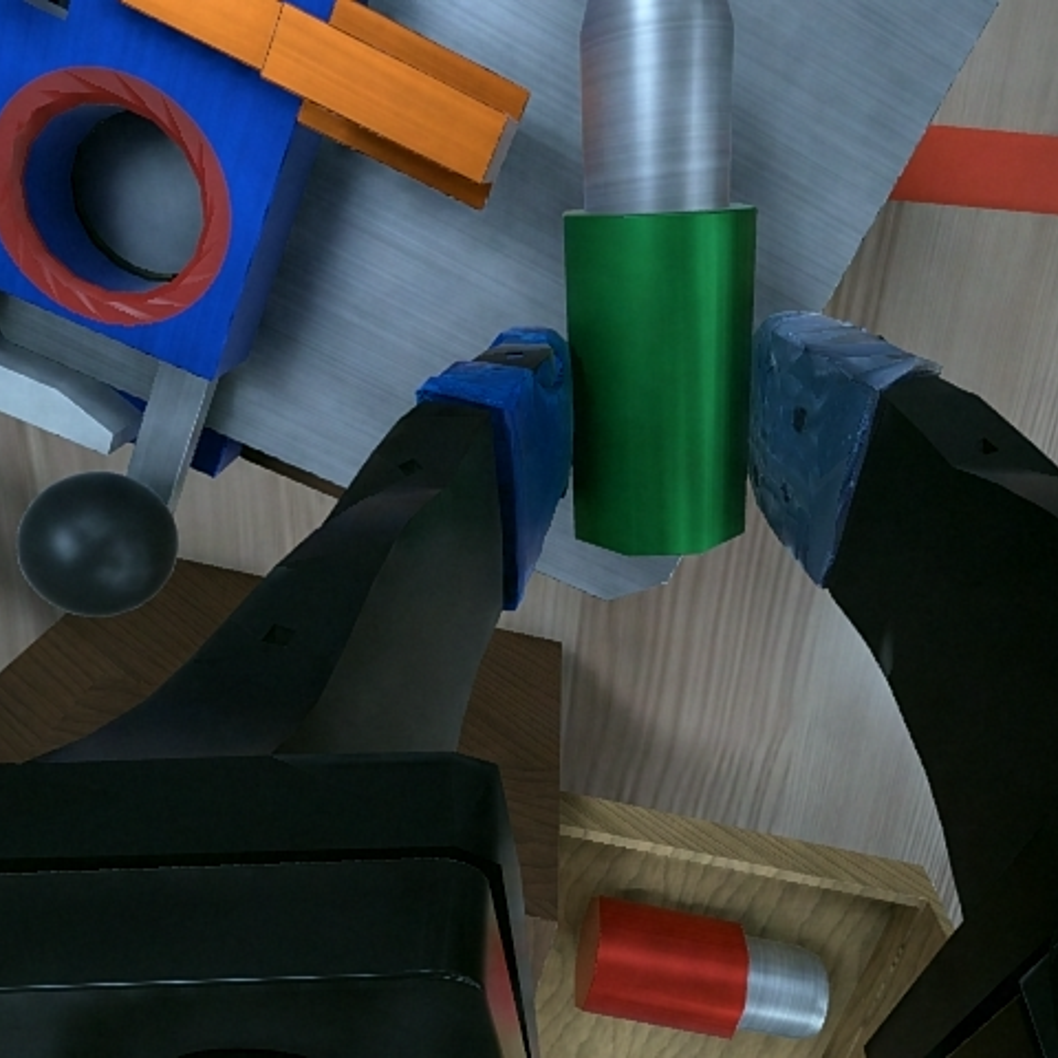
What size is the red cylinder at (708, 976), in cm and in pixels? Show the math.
True size: about 6.6 cm
Endpoints: (577, 950), (828, 1000)
Size in the image = sqrt((828 - 577)^2 + (1000 - 950)^2) = 256 px
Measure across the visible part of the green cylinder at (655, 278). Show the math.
True size: about 2.2 cm
Endpoints: (567, 278), (753, 278)
Size in the image = 753 - 567 = 186 px
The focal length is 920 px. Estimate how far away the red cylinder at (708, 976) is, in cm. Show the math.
Distance from the camera = focal length * true size / size in the image = 920 * 6.6 / 256 = 23.7 cm
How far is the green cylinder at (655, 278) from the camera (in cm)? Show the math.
Distance from the camera = focal length * true size / size in the image = 920 * 2.2 / 186 = 10.9 cm
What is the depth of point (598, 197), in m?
0.104
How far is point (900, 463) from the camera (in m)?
0.089
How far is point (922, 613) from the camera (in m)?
0.090
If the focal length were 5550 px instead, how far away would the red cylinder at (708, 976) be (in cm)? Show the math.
Distance from the camera = focal length * true size / size in the image = 5550 * 6.6 / 256 = 143.1 cm
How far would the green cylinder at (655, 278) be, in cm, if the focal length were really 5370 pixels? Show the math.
Distance from the camera = focal length * true size / size in the image = 5370 * 2.2 / 186 = 63.5 cm
